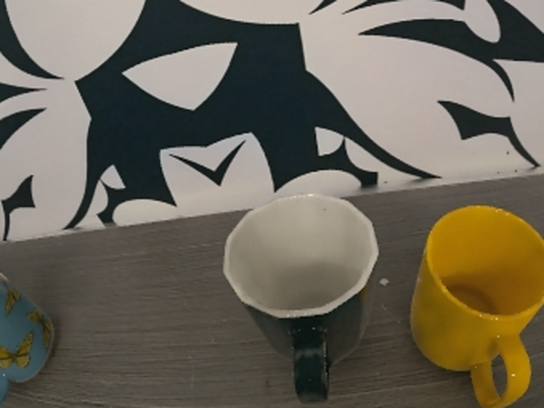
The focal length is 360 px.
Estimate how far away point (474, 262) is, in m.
0.250
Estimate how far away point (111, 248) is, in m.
0.374
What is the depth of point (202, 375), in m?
0.264
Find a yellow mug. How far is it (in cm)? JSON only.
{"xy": [483, 288], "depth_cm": 26.0}
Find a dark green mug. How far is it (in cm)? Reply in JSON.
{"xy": [299, 304], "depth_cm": 28.6}
